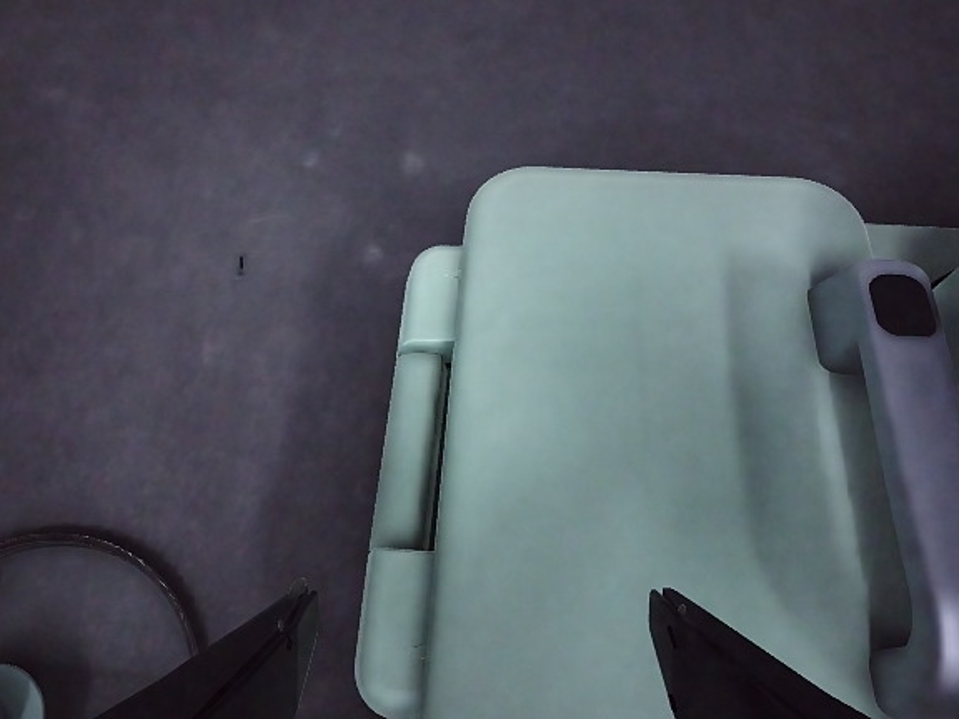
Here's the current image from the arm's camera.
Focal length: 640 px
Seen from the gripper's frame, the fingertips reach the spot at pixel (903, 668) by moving 11.5cm to the right, 4.5cm down and 4.7cm forward.
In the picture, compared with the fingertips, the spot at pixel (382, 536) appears higher.
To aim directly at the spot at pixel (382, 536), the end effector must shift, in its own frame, down.
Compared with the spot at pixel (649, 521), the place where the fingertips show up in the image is lower.
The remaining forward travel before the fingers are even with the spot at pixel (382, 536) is 10.1cm.
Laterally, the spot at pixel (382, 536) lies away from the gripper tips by 3.5cm to the left.
